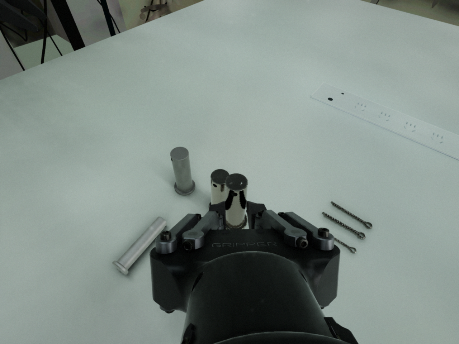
The in-plane displacement between the gripper axis and the flat rectangular strip at (394, 125) amounts to 27.2 cm right and 7.6 cm up.
In the tool frame, the up-or-down offset from the tool line to the cotter pin at (331, 219) is 3.6 cm down.
Relative to the jaws, the side-to-side position of the thick pin at (179, 169) is 5.9 cm left.
With respect to the gripper tips, the lateral displacement of the cotter pin at (331, 219) is 11.7 cm right.
Ignoring sideways offset, the thick pin at (179, 169) is ahead of the fingertips along the gripper's axis by 3.8 cm.
